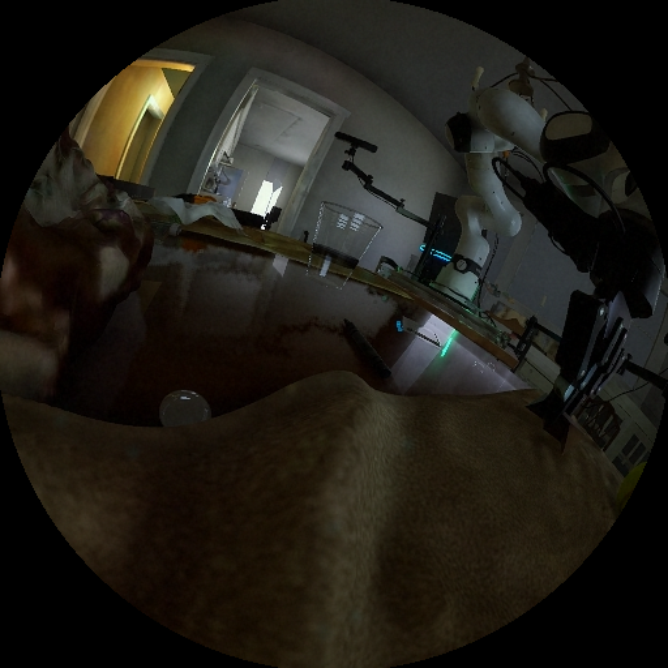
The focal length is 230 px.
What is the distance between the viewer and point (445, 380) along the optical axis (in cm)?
18.7

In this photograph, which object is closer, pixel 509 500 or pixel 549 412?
pixel 509 500

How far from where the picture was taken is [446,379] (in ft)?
0.627

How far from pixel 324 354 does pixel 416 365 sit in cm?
9.0

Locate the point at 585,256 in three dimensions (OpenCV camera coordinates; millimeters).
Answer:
(274, -85, 136)

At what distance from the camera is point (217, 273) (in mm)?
200

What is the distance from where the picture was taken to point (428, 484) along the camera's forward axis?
0.222ft

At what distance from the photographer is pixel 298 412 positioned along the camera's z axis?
0.214 ft

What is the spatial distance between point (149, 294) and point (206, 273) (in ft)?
0.257

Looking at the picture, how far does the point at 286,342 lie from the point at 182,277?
0.366 ft

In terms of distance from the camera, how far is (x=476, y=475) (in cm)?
7.4

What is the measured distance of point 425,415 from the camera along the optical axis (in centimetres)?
10.7

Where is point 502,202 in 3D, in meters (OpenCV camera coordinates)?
(0.519, -0.403, 0.503)

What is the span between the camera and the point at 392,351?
0.197m

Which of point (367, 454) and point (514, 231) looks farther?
point (514, 231)

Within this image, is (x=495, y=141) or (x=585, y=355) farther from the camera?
(x=495, y=141)

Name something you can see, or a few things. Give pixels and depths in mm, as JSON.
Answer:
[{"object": "crayon", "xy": [363, 346], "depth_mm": 168}, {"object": "white tissue", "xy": [180, 208], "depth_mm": 266}, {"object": "glass bead", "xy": [191, 401], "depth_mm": 61}, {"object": "clear cup", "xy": [345, 226], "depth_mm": 271}]

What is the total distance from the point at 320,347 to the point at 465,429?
0.103 meters
